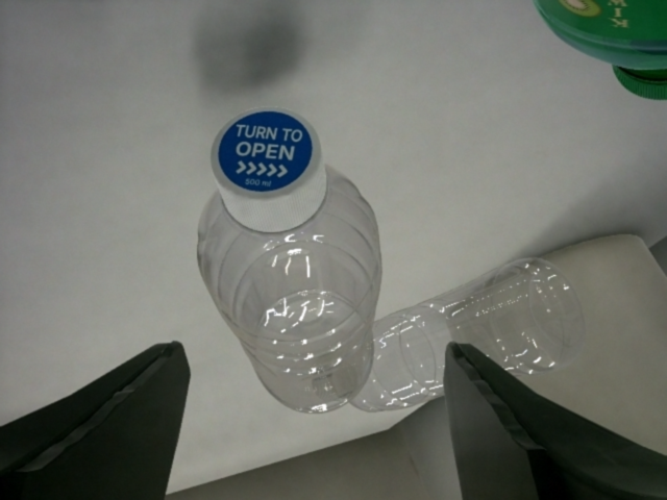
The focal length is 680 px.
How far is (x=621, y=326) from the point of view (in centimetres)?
42.6

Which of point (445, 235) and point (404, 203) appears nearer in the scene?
point (404, 203)

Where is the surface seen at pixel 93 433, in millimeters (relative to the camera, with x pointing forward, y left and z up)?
(98, 35, -27)

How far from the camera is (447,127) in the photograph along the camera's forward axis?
0.259 m

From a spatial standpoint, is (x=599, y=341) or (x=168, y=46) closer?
(x=168, y=46)

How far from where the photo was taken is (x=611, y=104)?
0.937ft

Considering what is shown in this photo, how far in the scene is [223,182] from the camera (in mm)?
173

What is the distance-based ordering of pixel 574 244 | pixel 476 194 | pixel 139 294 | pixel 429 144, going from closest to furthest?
1. pixel 429 144
2. pixel 139 294
3. pixel 476 194
4. pixel 574 244

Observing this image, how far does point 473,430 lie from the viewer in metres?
0.119

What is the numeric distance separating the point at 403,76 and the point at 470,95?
0.116 feet

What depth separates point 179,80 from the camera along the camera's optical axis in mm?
188

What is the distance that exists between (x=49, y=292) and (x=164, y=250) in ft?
0.164

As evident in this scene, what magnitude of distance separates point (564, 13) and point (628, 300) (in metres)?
0.337

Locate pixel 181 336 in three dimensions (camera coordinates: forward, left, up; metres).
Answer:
(0.372, 0.084, -0.048)

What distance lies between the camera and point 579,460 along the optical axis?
80 millimetres

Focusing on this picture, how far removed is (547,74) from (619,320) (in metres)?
0.235

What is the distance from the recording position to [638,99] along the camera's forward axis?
28.9 centimetres

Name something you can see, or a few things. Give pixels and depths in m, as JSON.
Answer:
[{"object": "clear plastic bottle", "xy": [311, 296], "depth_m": 0.204}]
